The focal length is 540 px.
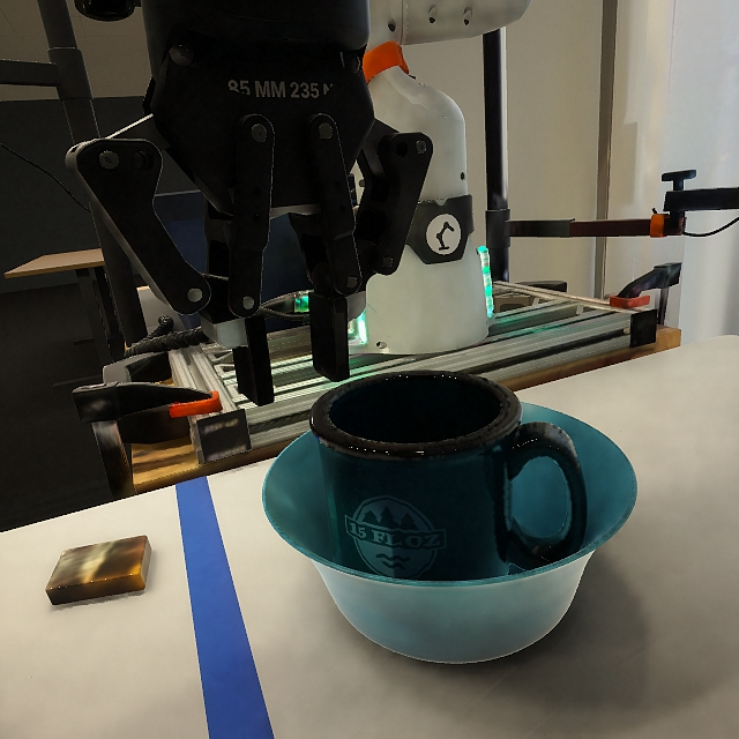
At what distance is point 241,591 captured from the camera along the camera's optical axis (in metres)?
0.297

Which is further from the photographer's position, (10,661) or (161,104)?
(10,661)

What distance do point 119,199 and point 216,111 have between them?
1.67 inches

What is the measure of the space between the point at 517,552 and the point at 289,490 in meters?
0.120

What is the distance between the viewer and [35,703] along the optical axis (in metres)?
0.241

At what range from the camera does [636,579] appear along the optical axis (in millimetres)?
275

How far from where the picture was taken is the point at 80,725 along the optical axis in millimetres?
228

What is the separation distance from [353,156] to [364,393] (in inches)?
5.25

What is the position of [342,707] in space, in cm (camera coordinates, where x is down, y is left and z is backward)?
(14.0, 1.1, -22.4)

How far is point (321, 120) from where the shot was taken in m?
0.188

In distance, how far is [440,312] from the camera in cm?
51.3

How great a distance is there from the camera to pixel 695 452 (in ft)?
1.270

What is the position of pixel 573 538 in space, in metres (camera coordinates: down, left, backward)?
(0.080, -0.096, -0.255)

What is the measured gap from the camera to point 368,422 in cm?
30.8

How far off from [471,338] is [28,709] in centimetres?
42.5

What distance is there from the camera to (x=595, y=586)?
274 millimetres

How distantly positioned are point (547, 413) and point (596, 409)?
18.0 centimetres

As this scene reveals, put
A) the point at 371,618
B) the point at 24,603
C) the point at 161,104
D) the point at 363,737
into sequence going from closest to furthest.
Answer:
the point at 161,104
the point at 363,737
the point at 371,618
the point at 24,603

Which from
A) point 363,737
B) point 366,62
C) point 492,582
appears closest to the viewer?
point 492,582

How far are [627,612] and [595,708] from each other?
5.8 cm

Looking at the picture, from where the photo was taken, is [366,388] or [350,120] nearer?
[350,120]

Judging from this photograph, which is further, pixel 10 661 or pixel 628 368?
pixel 628 368

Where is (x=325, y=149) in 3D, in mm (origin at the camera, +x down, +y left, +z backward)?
(-78, 16, -192)
